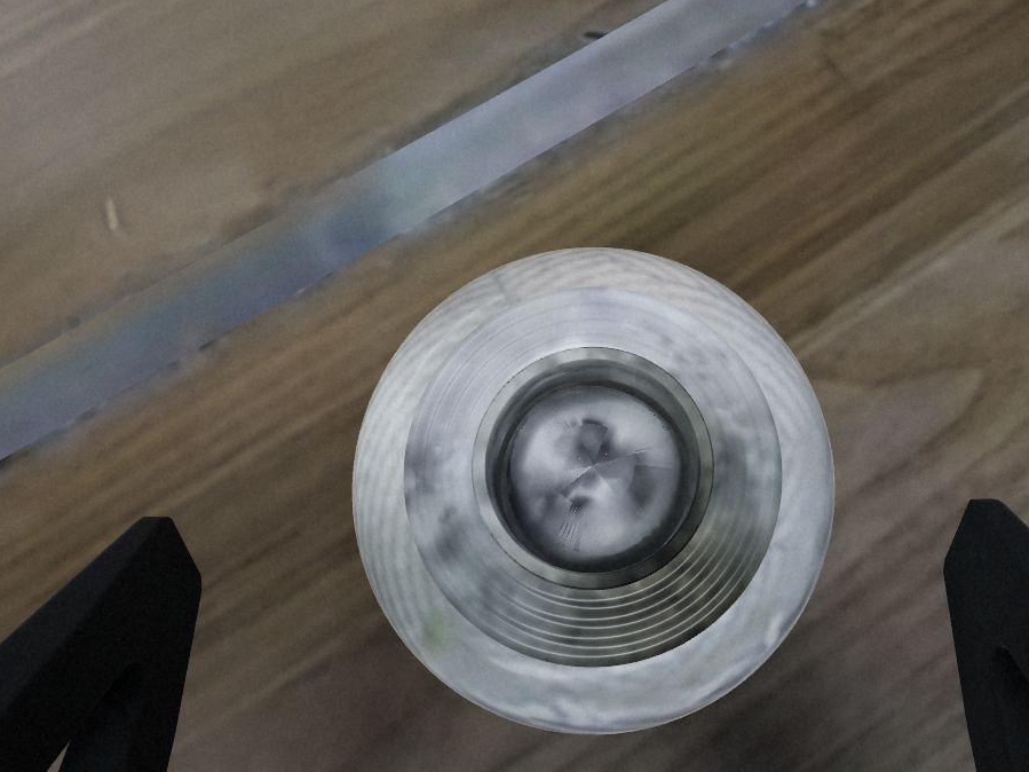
Measured across, the white string spool comes to 1.8 inches.
The white string spool sits 3.7 inches from the camera.
